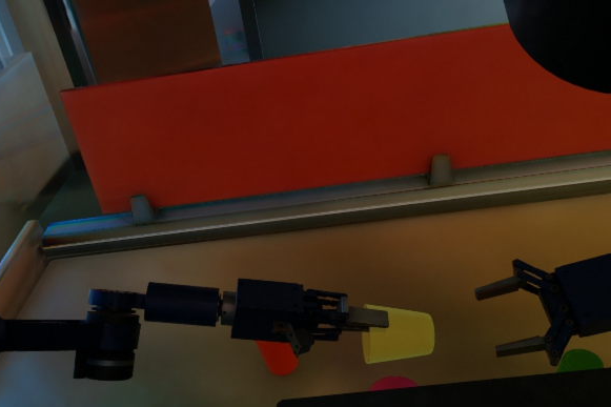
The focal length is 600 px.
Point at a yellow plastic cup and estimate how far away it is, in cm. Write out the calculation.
Pixel: (381, 345)
Edge pixels: (398, 309), (398, 359)
Span in the image = 359 − 309 = 50 px
True span ≈ 6.4 cm
Distance from the camera = focal length × true span / span in the image = 600 × 6.4 / 50 = 76.8 cm
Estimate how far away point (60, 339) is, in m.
0.67
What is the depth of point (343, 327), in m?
0.76
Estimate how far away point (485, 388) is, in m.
0.21
